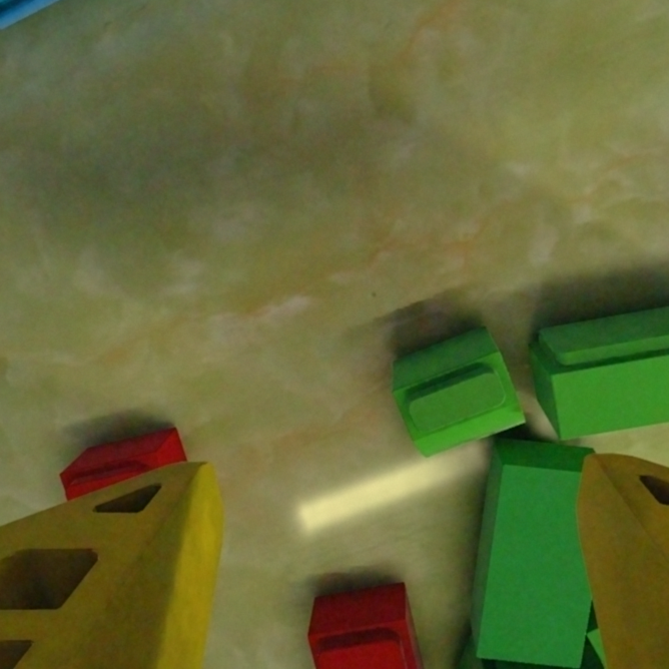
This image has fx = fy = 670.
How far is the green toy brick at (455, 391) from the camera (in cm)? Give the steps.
True size ≈ 3.2 cm
Opposite edges: (400, 413), (507, 372)
Size in the image = √((507 − 400)² + (413 − 372)²) = 115 px
Distance = focal length × true size / size in the image = 670 × 3.2 / 115 = 18.6 cm
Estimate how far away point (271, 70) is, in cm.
20.0
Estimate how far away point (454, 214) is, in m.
0.206
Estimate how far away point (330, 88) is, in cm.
20.0
